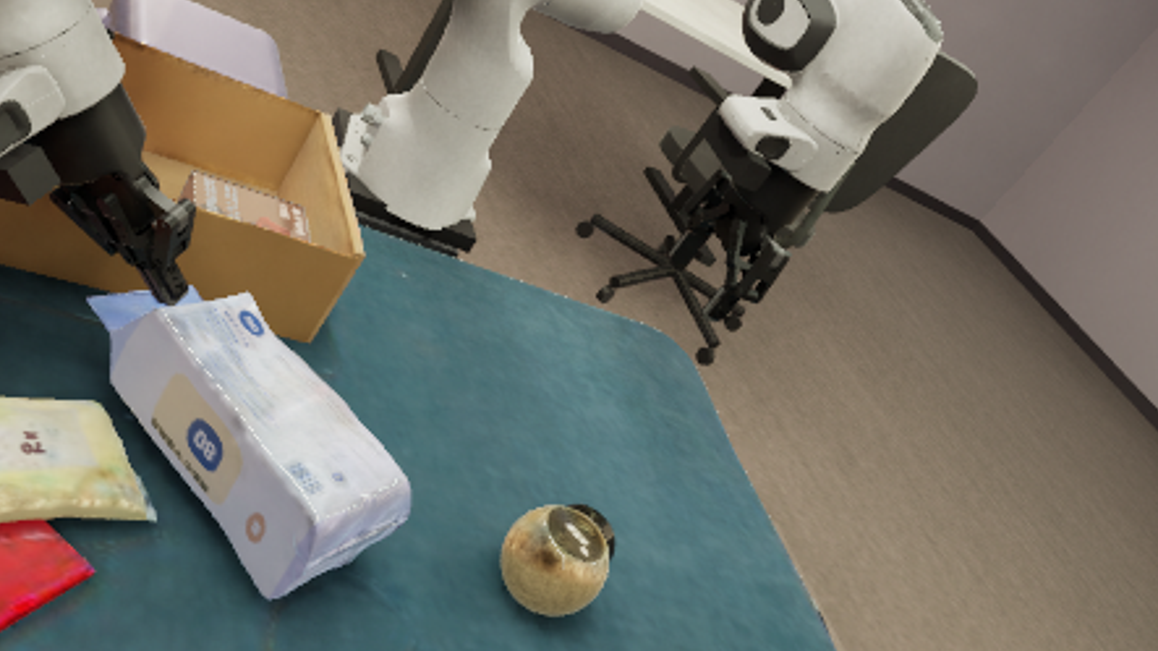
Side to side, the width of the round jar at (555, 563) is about 0.090 m.
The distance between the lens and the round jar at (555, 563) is 0.884 m.
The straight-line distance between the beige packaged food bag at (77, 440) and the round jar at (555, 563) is 0.373 m.
